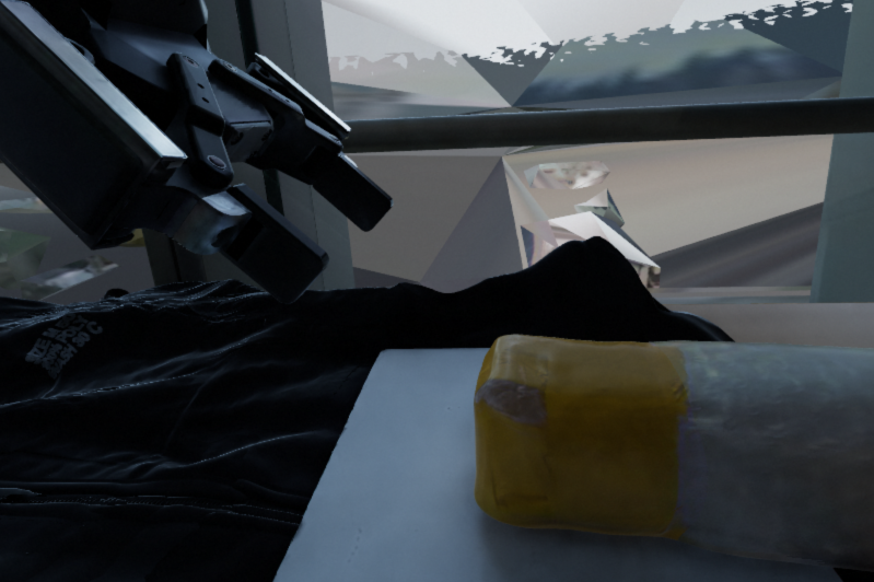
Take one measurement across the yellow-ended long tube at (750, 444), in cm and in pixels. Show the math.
True size ≈ 7.9 cm
Edge pixels: (744, 556), (757, 342)
Size in pixels = √((757 - 744)² + (556 - 342)²) = 214 px
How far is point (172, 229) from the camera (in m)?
0.132
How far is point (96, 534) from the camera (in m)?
0.194
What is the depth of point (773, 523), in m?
0.156
